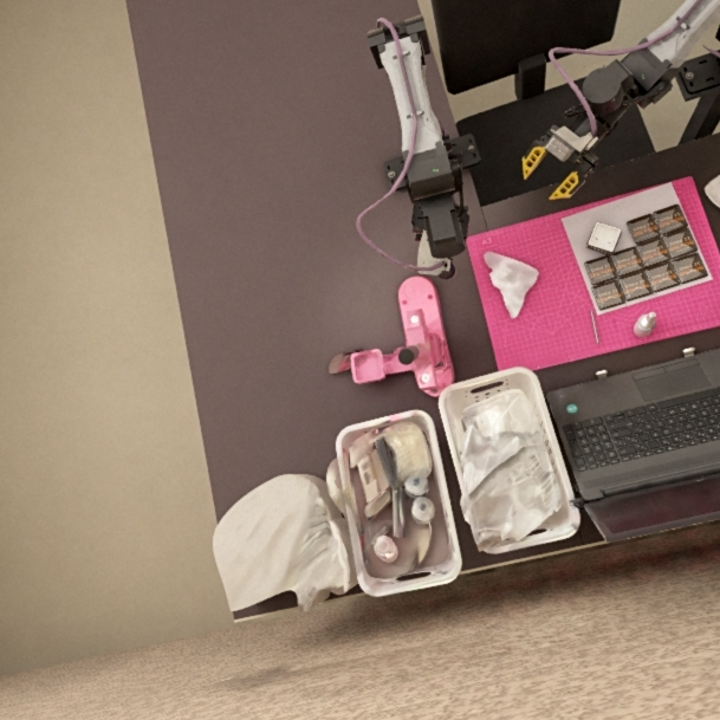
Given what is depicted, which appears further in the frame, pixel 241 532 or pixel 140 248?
pixel 140 248

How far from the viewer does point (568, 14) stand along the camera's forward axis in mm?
1516

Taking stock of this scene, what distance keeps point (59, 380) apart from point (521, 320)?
1.763 meters

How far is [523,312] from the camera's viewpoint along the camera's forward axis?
55.04 inches

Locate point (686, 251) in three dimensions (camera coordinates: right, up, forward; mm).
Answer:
(623, 209, 1342)

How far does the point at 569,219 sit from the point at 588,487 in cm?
54.1

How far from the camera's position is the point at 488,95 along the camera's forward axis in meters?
2.280

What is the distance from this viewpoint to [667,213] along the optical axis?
4.463 feet

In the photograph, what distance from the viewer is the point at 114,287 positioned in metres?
2.472

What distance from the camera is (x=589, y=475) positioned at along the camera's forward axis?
121.5 centimetres

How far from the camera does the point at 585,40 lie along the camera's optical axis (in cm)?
163.0

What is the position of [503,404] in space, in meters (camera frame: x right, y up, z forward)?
(0.260, -0.081, 1.281)

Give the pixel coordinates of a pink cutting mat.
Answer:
(549, 338)

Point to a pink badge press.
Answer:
[423,355]

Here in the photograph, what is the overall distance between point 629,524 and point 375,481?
1.499 ft

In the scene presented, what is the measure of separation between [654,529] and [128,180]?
2210mm

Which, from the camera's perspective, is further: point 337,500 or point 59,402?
point 59,402

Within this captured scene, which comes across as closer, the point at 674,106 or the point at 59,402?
the point at 674,106

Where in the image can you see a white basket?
(389, 586)

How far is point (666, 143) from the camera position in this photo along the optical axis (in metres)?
2.130
